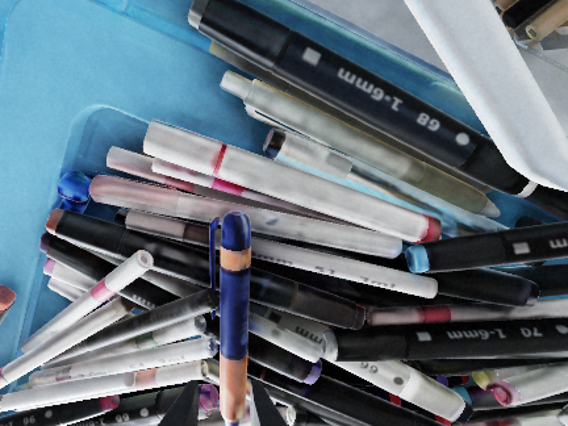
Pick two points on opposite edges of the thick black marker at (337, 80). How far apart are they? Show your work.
True size ≈ 12.1 cm
Endpoints: (192, 2), (475, 155)
Apparent size = √((475 − 192)² + (155 − 2)²) = 322 px
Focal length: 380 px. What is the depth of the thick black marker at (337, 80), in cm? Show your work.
Distance from the camera = focal length × true size / apparent size = 380 × 12.1 / 322 = 14.3 cm
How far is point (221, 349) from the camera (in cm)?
17.1
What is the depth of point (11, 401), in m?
0.225
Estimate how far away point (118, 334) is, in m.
0.189
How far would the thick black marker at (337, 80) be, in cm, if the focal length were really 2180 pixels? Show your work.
Distance from the camera = focal length × true size / apparent size = 2180 × 12.1 / 322 = 81.9 cm
